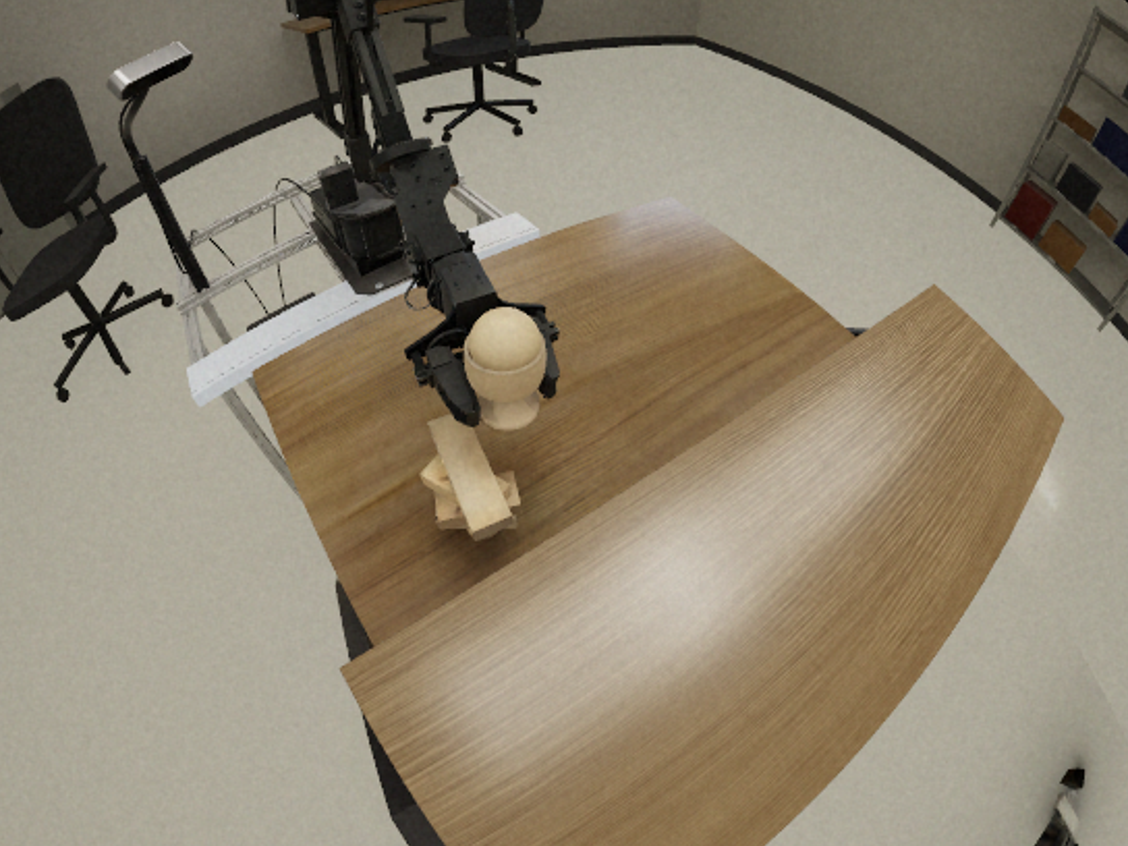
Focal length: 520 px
To fit around the wooden ball @ x=492, y=345, the fingers should spread 41 mm.
In this image, the depth of the wooden cup @ x=498, y=397 is roughly 299 mm.
The straight-line distance between the rectangular block @ x=459, y=453 and the wooden ball @ x=492, y=345 is 104 mm.
Of the two, the wooden ball @ x=492, y=345 and the rectangular block @ x=459, y=453, the farther is the rectangular block.
